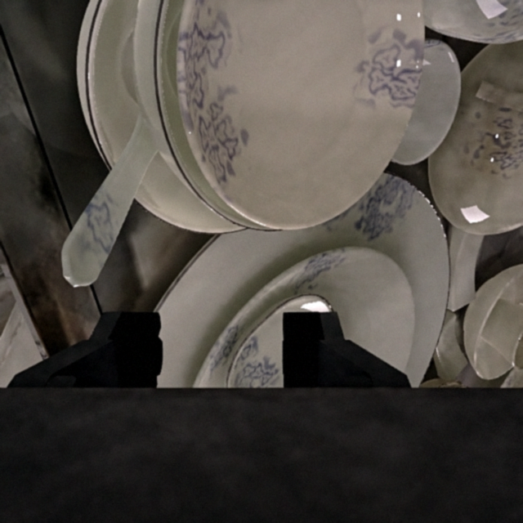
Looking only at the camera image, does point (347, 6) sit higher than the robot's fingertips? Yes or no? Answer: Yes.
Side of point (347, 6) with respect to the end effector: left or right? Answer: right
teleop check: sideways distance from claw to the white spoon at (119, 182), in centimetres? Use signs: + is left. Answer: 3.5
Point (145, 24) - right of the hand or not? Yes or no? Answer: No.
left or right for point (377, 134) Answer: right
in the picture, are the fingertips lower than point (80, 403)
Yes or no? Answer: No.
